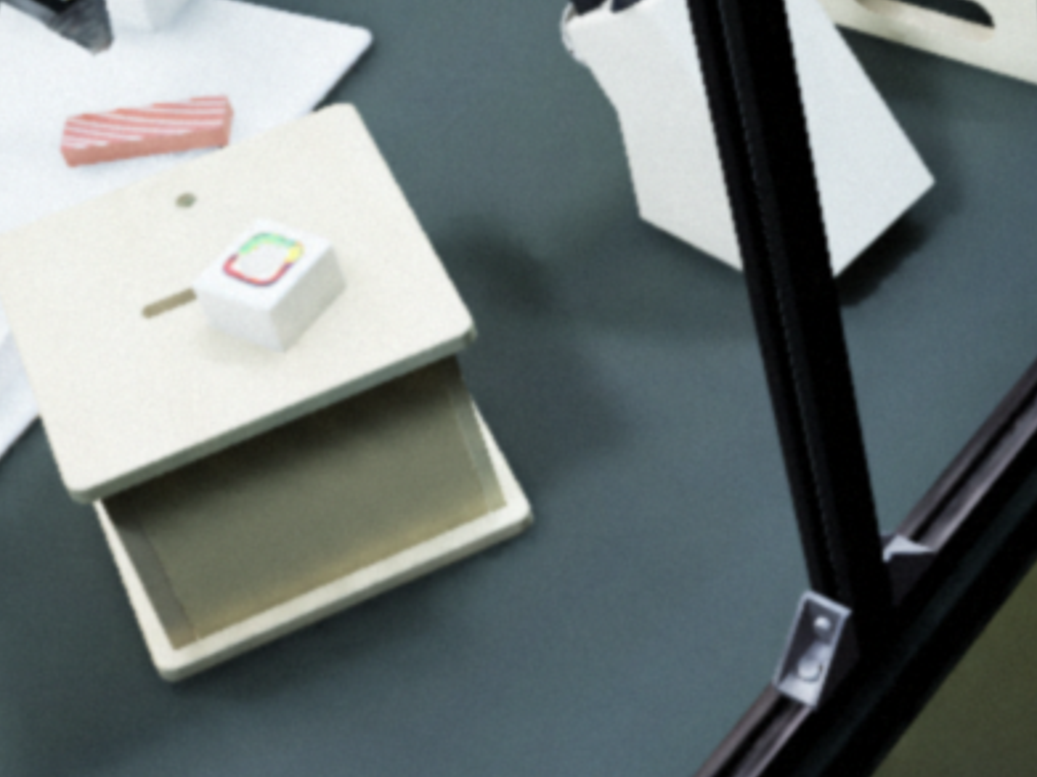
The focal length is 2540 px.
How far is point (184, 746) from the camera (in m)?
0.922
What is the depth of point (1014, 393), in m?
0.973
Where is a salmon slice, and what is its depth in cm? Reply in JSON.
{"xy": [202, 131], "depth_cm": 114.3}
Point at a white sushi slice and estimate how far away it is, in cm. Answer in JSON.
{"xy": [237, 287], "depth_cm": 89.6}
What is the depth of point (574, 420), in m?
1.015
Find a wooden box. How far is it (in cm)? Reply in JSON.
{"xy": [218, 552], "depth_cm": 92.1}
